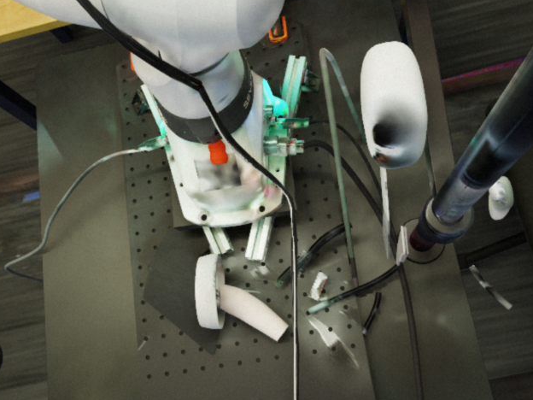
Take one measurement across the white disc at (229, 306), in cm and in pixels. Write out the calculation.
True span ~ 7.1 cm
Opposite edges: (208, 328), (246, 291)
Span in pixels = sqrt((246 - 208)**2 + (328 - 291)**2) = 53 px
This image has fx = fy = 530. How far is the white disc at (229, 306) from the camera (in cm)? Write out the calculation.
Depth = focal length * true span / span in pixels = 530 * 7.1 / 53 = 71.0 cm
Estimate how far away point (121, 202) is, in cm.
81.7
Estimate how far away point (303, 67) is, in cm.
78.4
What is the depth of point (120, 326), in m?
0.768
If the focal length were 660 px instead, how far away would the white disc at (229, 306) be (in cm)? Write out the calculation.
Depth = focal length * true span / span in pixels = 660 * 7.1 / 53 = 88.4 cm
